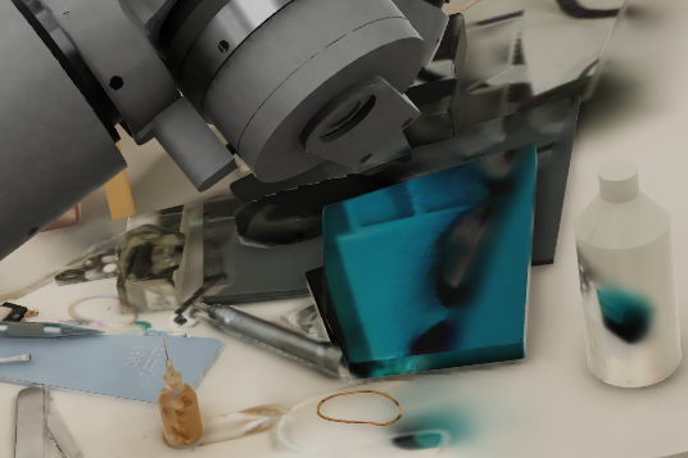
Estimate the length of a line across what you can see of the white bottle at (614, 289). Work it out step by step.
Real size ≈ 5.3 cm
Edges: (581, 293), (676, 284)
Size in the image = √((676 − 581)² + (293 − 284)²) = 95 px
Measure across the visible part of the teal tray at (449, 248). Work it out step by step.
Real size ≈ 14.3 cm
Edges: (305, 278), (532, 251)
Size in the image = √((532 − 305)² + (278 − 251)²) = 229 px
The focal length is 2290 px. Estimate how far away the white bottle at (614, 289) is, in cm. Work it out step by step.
Distance from the camera = focal length × real size ÷ size in the image = 2290 × 5.3 ÷ 95 = 127.8 cm
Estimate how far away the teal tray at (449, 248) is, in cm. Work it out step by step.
Distance from the camera = focal length × real size ÷ size in the image = 2290 × 14.3 ÷ 229 = 143.0 cm
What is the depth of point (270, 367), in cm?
142.8
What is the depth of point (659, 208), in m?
1.291
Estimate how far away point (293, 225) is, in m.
1.523
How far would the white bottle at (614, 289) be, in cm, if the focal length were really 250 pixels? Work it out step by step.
Distance from the camera = focal length × real size ÷ size in the image = 250 × 5.3 ÷ 95 = 13.9 cm
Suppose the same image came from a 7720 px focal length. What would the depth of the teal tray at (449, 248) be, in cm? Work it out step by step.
Distance from the camera = focal length × real size ÷ size in the image = 7720 × 14.3 ÷ 229 = 482.1 cm
